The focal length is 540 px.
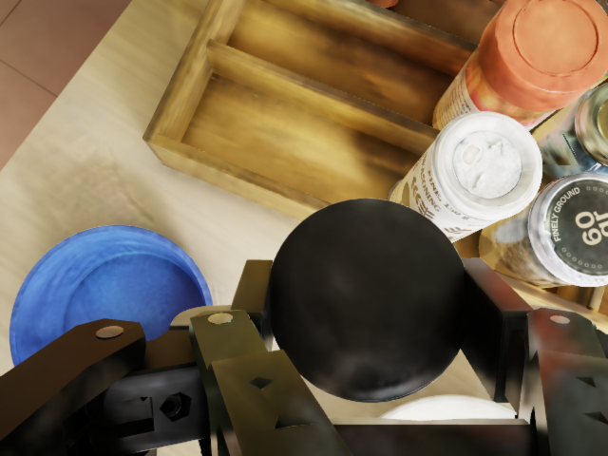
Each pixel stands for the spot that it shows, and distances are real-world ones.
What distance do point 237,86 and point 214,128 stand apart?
0.105 feet

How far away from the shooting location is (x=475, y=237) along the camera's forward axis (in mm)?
340

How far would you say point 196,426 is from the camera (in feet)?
0.321

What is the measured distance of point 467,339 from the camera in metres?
0.132

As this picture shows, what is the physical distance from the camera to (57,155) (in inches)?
13.78

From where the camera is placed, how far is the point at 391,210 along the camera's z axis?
0.138 metres

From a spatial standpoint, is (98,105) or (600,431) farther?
(98,105)

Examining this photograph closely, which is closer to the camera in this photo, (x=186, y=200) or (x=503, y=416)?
(x=503, y=416)

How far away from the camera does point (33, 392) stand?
7.7 cm

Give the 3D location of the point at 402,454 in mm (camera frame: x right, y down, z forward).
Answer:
(12, 28, 67)

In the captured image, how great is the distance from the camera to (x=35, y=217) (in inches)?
13.49

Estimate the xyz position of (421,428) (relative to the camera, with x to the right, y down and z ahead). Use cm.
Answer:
(1.6, 2.7, 7.2)

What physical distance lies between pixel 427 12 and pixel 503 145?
0.557 ft

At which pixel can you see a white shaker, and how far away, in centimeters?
[467, 158], 23.8 centimeters

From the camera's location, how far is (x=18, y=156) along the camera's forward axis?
1.145 ft

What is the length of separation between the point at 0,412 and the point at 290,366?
0.039 meters

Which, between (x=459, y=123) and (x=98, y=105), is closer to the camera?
(x=459, y=123)

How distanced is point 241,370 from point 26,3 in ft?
5.151
